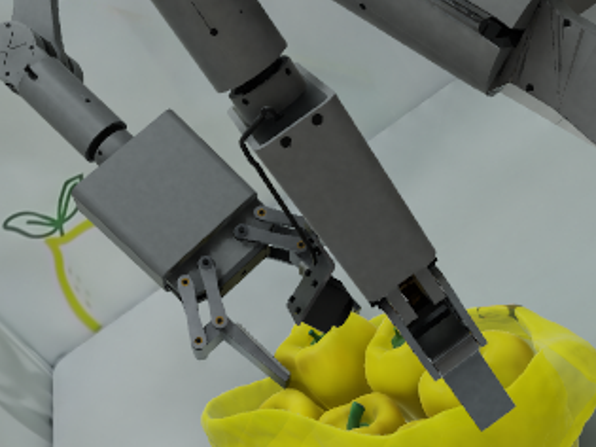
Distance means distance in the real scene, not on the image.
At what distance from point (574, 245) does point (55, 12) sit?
0.455 meters

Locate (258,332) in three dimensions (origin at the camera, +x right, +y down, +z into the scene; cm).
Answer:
(-3.7, 10.3, 104.0)

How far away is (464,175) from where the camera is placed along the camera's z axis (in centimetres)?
105.1

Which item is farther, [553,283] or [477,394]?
[553,283]

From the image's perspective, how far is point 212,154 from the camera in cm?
80.7

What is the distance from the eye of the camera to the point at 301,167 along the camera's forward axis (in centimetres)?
48.1

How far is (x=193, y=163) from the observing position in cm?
80.3

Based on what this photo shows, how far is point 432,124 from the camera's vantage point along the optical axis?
1.192 m

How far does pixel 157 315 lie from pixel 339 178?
0.752m

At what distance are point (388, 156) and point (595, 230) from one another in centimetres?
37.7

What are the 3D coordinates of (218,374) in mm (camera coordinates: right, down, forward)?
(-73, 140, 1020)

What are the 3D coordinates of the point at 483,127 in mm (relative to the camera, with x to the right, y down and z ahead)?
(190, -98, 1110)

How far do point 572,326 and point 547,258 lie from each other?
3.85 inches

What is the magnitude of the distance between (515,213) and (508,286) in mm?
105

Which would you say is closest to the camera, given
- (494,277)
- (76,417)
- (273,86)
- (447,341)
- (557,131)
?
(273,86)

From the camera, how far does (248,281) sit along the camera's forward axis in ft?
3.749

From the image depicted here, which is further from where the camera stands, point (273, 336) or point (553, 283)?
point (273, 336)

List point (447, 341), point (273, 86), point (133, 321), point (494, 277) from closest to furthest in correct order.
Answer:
point (273, 86) → point (447, 341) → point (494, 277) → point (133, 321)

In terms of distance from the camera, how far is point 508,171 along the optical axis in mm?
1006

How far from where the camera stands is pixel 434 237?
0.988 meters

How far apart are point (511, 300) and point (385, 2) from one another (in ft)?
1.469

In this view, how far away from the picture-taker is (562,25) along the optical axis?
1.371 feet

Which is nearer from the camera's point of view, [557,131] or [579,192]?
[579,192]
